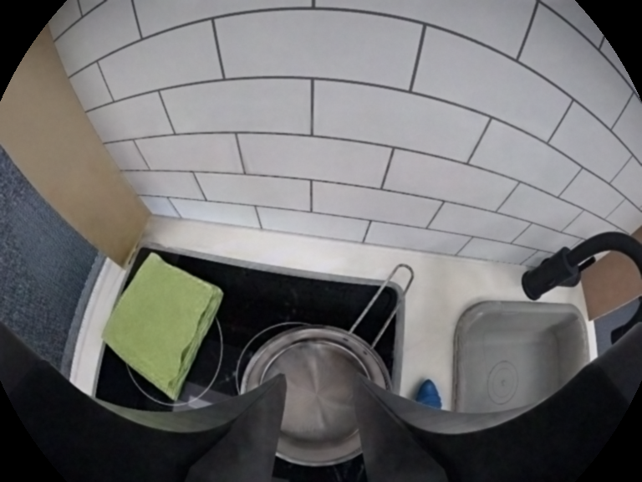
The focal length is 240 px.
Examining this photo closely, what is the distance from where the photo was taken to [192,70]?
96 mm

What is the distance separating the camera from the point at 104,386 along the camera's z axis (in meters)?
0.129

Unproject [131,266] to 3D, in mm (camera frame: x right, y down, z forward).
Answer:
(-195, 26, 194)

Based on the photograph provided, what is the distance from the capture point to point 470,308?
185mm

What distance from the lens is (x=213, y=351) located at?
0.532ft

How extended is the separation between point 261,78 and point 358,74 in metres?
0.049

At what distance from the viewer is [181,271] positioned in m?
0.188

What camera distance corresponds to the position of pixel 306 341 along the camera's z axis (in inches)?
6.67

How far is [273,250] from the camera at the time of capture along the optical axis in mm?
214

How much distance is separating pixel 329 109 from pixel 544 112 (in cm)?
12.4

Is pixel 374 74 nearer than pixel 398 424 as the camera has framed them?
No

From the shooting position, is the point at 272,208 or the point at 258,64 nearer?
the point at 258,64

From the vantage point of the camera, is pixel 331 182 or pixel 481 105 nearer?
pixel 481 105

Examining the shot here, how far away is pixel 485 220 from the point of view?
0.166m

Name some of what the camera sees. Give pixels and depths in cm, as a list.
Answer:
- green cloth (185,308): 17.0 cm

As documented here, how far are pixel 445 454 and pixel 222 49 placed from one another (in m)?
0.159

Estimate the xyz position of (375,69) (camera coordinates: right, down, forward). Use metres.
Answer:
(0.026, -0.080, 0.091)

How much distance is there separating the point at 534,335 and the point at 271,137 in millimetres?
392
